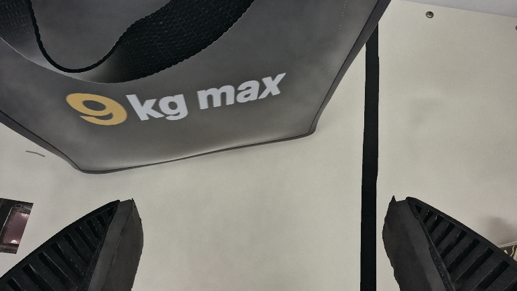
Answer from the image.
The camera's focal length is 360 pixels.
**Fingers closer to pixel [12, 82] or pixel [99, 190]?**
That would be pixel [12, 82].

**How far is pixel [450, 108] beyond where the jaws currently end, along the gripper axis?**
Pixel [450, 108] is 13.0 in ahead.

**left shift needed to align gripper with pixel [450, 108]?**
No.

